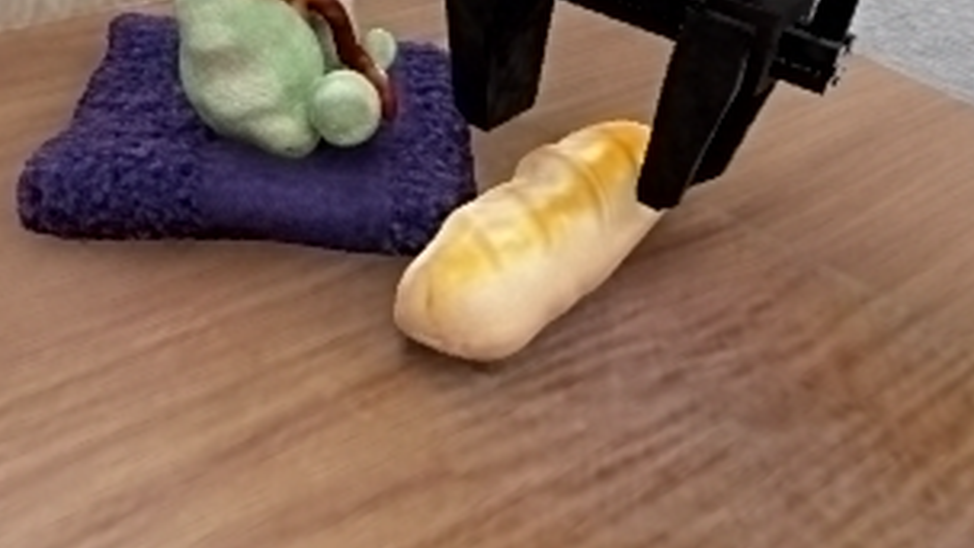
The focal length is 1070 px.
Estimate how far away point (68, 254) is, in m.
0.251
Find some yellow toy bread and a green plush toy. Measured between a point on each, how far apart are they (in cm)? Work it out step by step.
Yellow toy bread: pixel (546, 222), depth ≈ 22.8 cm
Green plush toy: pixel (238, 75), depth ≈ 25.2 cm
Offset across the image ≈ 7.7 cm
Depth offset = 25.2 - 22.8 = 2.4 cm
Straight-line distance = √(offset across the image² + depth offset²) = √(7.7² + 2.4²) = 8.1 cm
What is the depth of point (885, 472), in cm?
21.4
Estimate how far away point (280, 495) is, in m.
0.197
